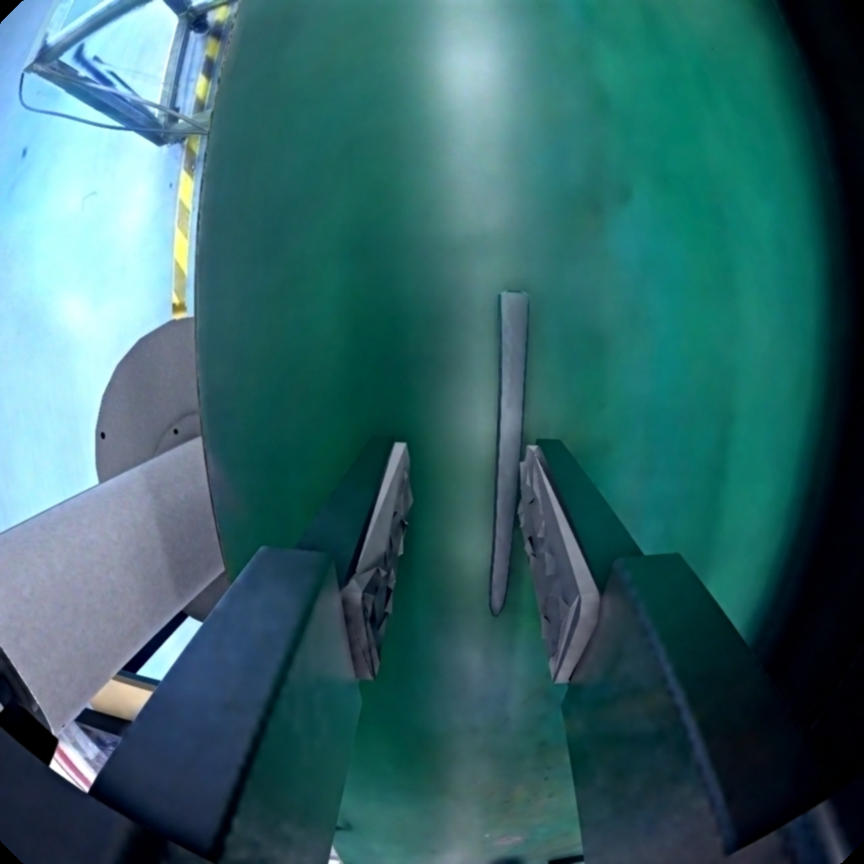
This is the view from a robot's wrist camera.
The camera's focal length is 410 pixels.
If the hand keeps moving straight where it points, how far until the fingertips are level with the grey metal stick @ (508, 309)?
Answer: About 0.9 inches along the axis.
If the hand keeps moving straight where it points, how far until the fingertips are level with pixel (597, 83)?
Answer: About 1.5 inches along the axis.
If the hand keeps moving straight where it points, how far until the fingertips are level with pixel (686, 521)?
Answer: About 0.7 inches along the axis.
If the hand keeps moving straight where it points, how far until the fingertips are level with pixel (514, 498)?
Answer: About 0.6 inches along the axis.
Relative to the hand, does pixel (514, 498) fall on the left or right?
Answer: Right, judging by the image.
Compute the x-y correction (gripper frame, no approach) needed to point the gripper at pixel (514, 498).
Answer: Move 0.5 inches to the right and 0.5 inches down.
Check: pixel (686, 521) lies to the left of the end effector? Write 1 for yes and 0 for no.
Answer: 0
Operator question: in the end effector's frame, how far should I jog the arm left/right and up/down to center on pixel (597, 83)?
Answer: The sideways and vertical offset from the gripper's axis to pixel (597, 83) is 1.4 inches to the right and 3.7 inches up.
